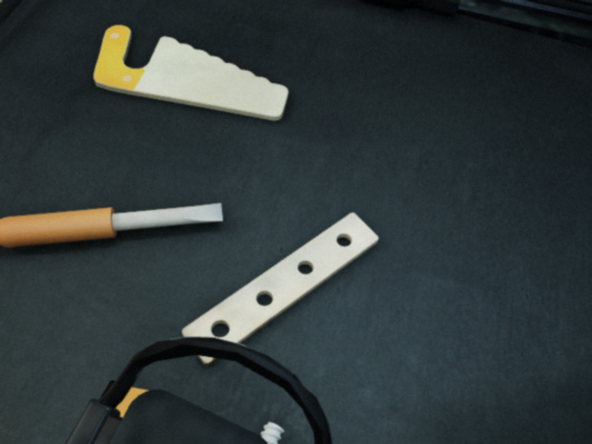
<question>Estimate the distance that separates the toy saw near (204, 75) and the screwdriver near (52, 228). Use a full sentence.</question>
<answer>The 3D distance between the toy saw near (204, 75) and the screwdriver near (52, 228) comes to 19 centimeters.</answer>
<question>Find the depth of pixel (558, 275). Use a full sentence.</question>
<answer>The camera sees pixel (558, 275) at a depth of 43 centimeters.</answer>
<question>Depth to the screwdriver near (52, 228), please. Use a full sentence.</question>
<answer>The camera sees the screwdriver near (52, 228) at a depth of 41 centimeters.</answer>
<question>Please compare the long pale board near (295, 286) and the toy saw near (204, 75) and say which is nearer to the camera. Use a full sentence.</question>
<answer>From the camera's viewpoint, the closer of the long pale board near (295, 286) and the toy saw near (204, 75) is the long pale board.</answer>
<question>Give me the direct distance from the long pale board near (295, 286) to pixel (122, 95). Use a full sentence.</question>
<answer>A string stretched from the long pale board near (295, 286) to pixel (122, 95) would measure 23 centimeters.</answer>
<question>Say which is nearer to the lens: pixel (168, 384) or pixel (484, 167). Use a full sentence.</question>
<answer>Of pixel (168, 384) and pixel (484, 167), the camera is closer to pixel (168, 384).</answer>
